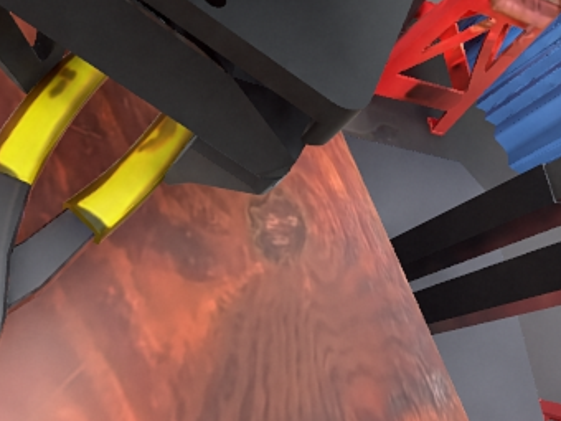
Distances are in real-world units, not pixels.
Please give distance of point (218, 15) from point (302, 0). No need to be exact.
2 centimetres.
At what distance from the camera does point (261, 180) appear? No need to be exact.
10 centimetres.
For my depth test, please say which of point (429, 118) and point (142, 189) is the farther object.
Point (429, 118).
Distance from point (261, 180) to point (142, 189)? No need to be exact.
7 centimetres.
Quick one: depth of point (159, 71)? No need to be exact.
9 centimetres.
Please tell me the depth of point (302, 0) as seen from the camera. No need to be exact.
9 centimetres.
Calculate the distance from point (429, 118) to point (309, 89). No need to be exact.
146 centimetres.
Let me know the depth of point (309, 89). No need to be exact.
8 centimetres.
